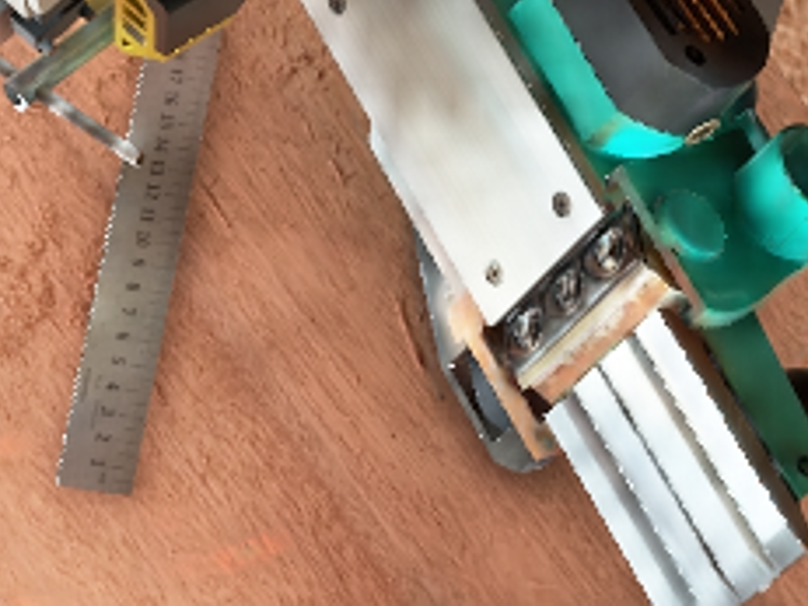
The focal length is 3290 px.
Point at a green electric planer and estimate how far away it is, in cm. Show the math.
Location: (596, 194)
Opposite edges: (426, 293), (758, 103)
Span in the image = √((758 − 426)² + (293 − 103)²) = 383 px
Actual span ≈ 14.4 cm
Depth = focal length × actual span ÷ span in the image = 3290 × 14.4 ÷ 383 = 123.7 cm
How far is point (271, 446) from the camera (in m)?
1.21
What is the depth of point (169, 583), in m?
1.17
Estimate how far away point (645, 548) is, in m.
1.15
